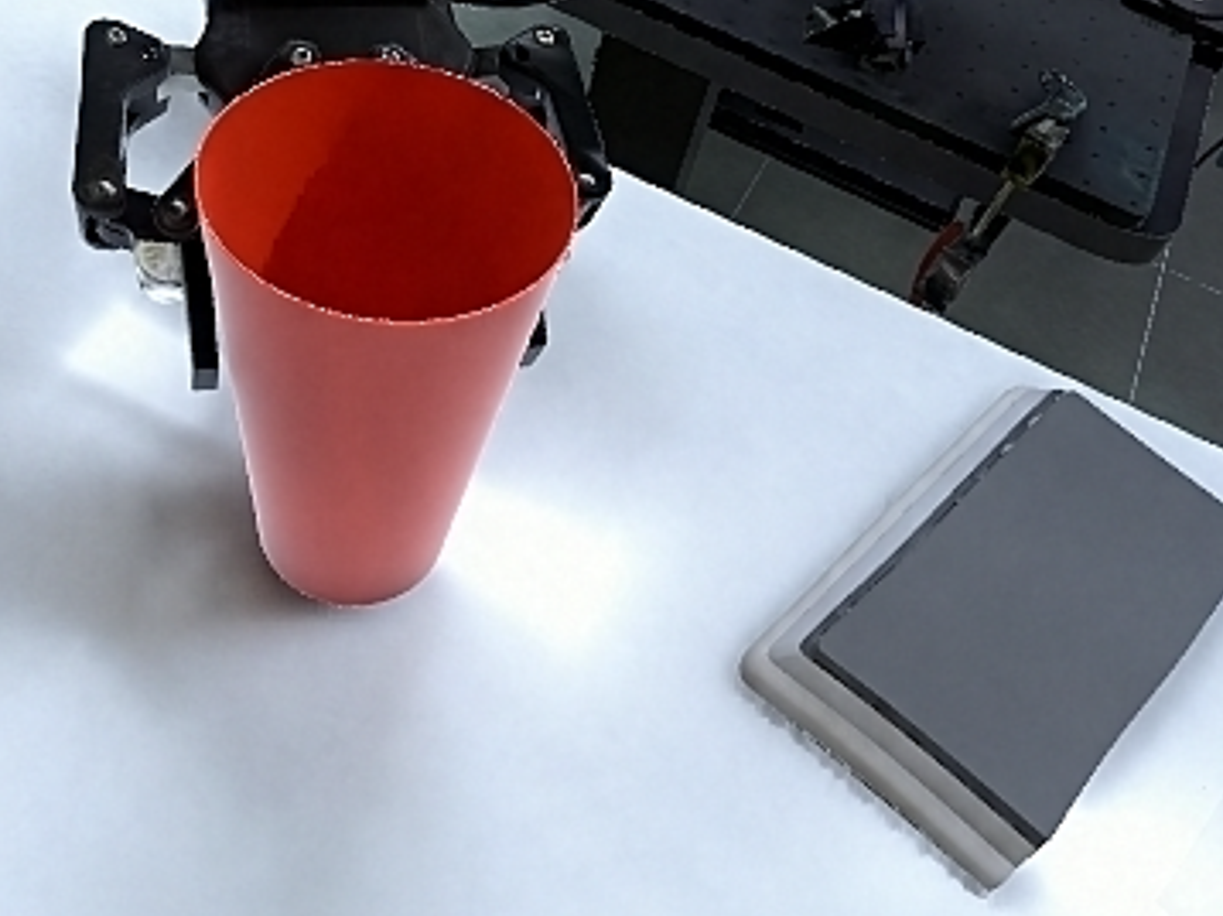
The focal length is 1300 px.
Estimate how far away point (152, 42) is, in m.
0.36
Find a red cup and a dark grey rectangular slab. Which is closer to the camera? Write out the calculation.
Red cup: at (319, 199), depth ≈ 35.0 cm
Dark grey rectangular slab: at (958, 702), depth ≈ 38.9 cm
Comparison: 35.0 < 38.9
Closer to the camera: red cup
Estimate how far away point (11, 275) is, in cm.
45.4
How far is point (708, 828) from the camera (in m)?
0.38
